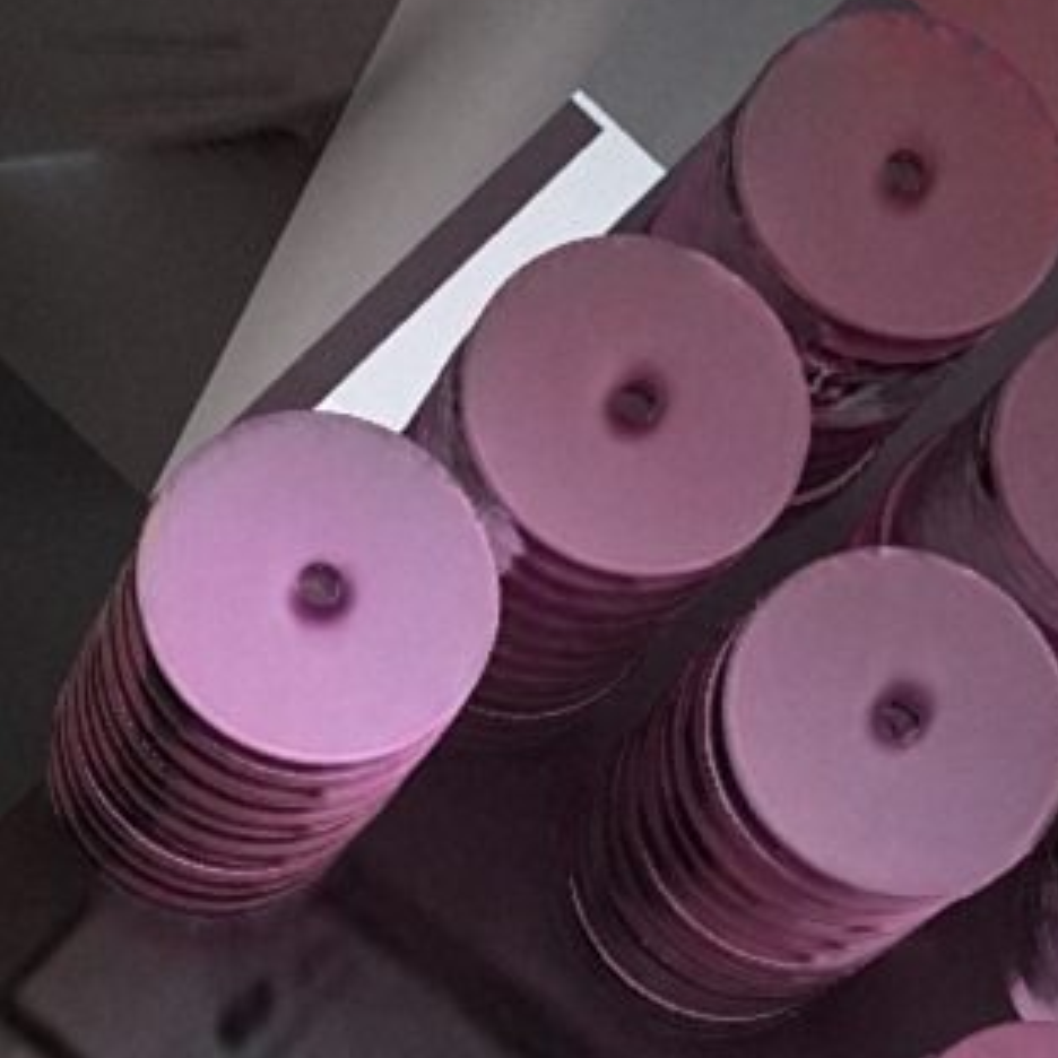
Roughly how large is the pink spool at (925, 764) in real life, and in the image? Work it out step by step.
Physical size ≈ 8.7 cm
Edge pixels: (763, 602), (1020, 859)
Size in pixels = sqrt((1020 - 763)^2 + (859 - 602)^2) = 363 px
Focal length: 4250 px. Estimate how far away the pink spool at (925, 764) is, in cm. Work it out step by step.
Distance from the camera = focal length * physical size / size in pixels = 4250 * 8.7 / 363 = 101.9 cm
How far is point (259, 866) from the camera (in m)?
1.10
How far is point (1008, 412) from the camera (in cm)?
105.3
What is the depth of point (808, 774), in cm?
101.5
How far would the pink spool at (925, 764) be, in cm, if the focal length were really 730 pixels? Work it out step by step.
Distance from the camera = focal length * physical size / size in pixels = 730 * 8.7 / 363 = 17.5 cm
